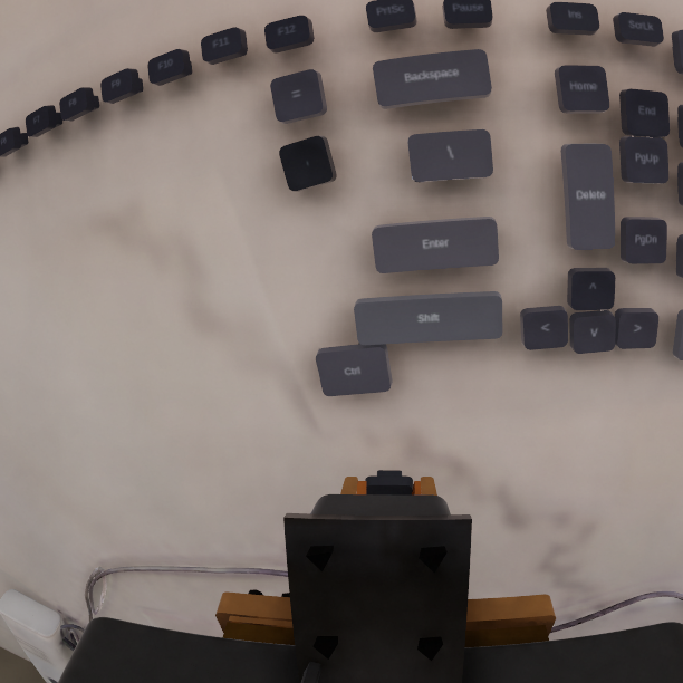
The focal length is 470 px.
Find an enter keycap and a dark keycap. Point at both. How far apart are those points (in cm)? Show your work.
Enter keycap: pixel (407, 240), depth ≈ 14.3 cm
Dark keycap: pixel (307, 162), depth ≈ 13.4 cm
Offset across the image ≈ 4.0 cm
Depth offset = 14.3 - 13.4 = 0.9 cm
Total distance = sqrt(offset across the image^2 + depth offset^2) = sqrt(4.0^2 + 0.9^2) = 4.1 cm
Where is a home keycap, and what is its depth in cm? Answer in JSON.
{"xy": [587, 89], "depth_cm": 11.6}
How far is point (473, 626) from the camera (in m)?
0.091
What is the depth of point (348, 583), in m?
0.065
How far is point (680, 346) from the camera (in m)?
0.149
